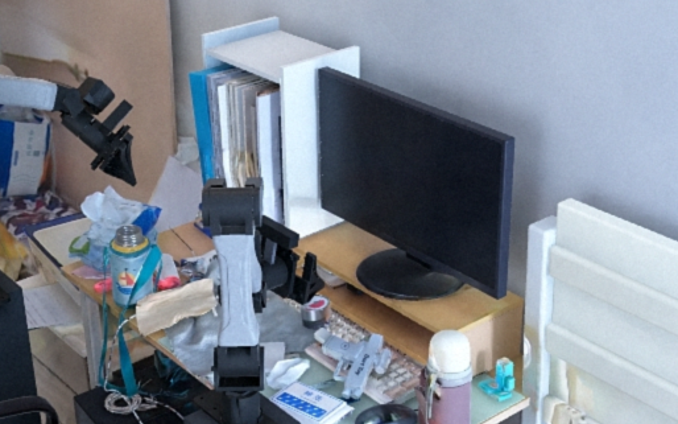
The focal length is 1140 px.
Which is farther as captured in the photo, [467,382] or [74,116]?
[74,116]

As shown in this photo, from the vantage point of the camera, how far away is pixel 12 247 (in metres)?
3.307

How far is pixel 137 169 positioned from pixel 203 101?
2.580 feet

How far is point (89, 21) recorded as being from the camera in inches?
122.02

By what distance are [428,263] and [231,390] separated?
47.6 cm

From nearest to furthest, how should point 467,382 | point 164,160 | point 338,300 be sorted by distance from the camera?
point 467,382
point 338,300
point 164,160

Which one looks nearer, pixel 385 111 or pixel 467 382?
pixel 467 382

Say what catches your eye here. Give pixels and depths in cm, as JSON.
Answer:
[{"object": "beige cloth", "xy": [160, 309], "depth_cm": 232.2}, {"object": "bottle", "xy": [441, 408], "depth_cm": 192.2}, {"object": "monitor", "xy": [425, 206], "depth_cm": 208.9}, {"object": "toy gun", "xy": [362, 358], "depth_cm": 208.6}, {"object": "flask", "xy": [139, 262], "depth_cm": 231.0}]

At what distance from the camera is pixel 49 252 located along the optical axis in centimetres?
276.0

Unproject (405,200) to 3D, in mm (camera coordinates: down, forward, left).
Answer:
(-22, 2128, -124)

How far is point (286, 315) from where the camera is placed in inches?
89.72

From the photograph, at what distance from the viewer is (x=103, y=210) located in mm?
2498

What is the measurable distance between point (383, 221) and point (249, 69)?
0.404 m

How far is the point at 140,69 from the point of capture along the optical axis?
2.944 meters

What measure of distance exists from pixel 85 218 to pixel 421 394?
4.336 ft

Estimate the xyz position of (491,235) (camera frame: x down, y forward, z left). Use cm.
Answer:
(4.1, 197.5, -26.2)

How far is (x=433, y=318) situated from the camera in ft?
6.778

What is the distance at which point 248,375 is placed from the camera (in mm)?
1869
